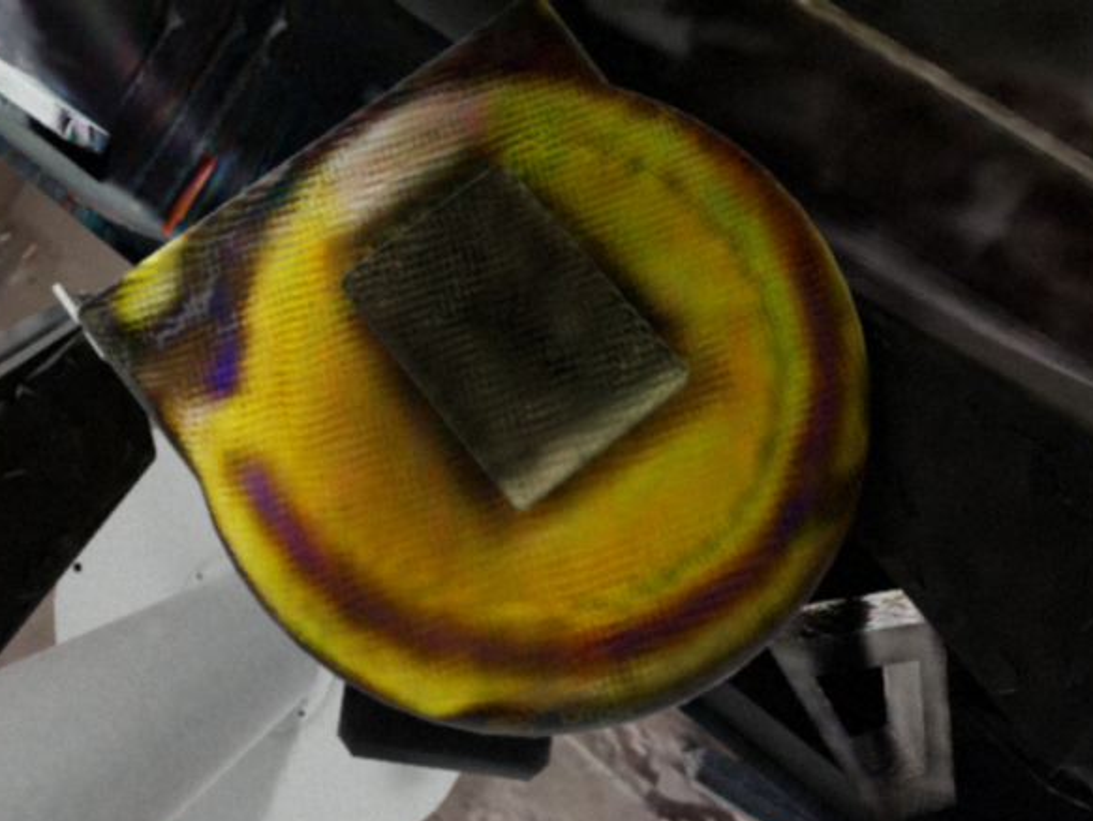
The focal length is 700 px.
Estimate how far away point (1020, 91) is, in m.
0.09
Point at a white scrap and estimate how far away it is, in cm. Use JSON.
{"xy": [12, 83], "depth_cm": 14.1}
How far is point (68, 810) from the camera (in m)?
0.40
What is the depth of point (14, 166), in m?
0.13
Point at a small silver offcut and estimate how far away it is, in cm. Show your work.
Position in the image: (898, 774)
Opposite edges: (822, 739), (946, 665)
Apparent size = √((946 − 822)² + (739 − 665)²) = 144 px
True size ≈ 2.1 cm
Depth = focal length × true size ÷ apparent size = 700 × 2.1 ÷ 144 = 10.2 cm
